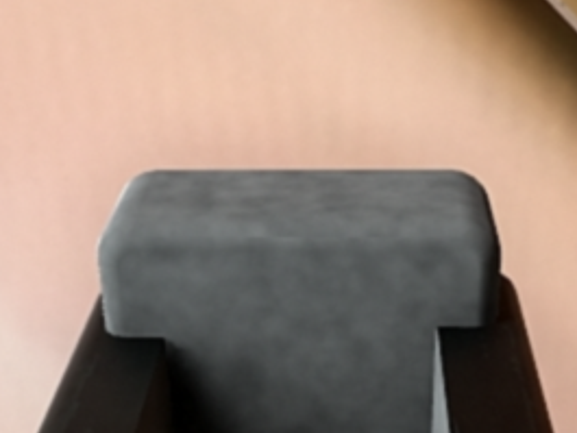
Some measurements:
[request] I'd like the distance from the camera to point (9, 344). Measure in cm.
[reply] 11.1 centimetres.
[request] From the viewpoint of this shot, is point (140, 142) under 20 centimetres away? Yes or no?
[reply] yes
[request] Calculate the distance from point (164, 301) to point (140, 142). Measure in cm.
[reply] Roughly 2.7 centimetres.
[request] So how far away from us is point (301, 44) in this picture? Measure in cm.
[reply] Looks like 9.9 centimetres.
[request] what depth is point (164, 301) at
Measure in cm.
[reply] The camera is 7.9 centimetres from point (164, 301).
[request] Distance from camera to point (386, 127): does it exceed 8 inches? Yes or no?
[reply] no
